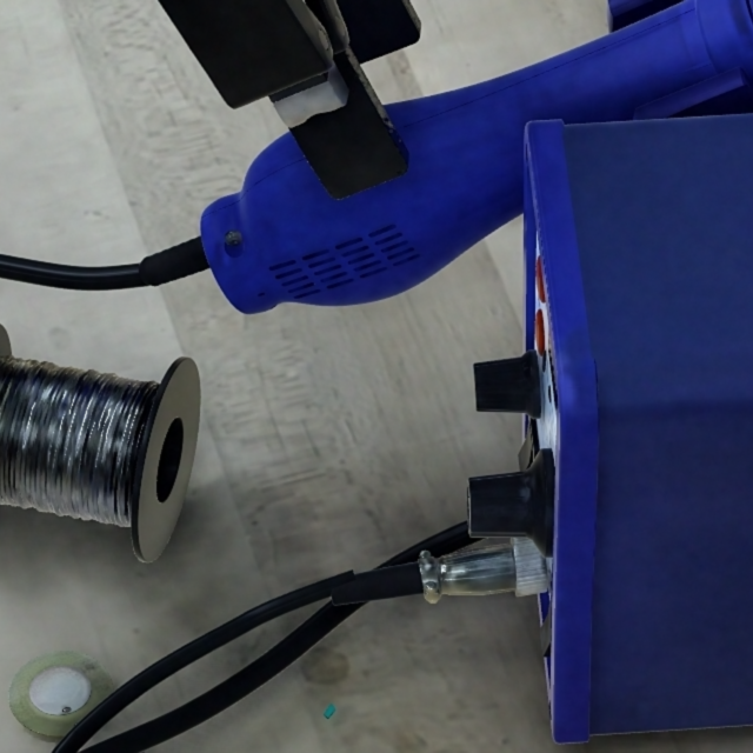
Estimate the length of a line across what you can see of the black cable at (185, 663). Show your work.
Physical span ≈ 8.0 cm
Endpoints: (60, 741), (327, 577)
Span in the image = √((327 - 60)² + (741 - 577)²) = 313 px
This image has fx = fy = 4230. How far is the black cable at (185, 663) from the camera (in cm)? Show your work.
Depth = focal length × physical span / span in the image = 4230 × 8.0 / 313 = 108.1 cm
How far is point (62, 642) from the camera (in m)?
1.11
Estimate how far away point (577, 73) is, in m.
1.08
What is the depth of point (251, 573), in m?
1.12
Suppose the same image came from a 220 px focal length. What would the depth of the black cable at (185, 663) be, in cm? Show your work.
Depth = focal length × physical span / span in the image = 220 × 8.0 / 313 = 5.6 cm
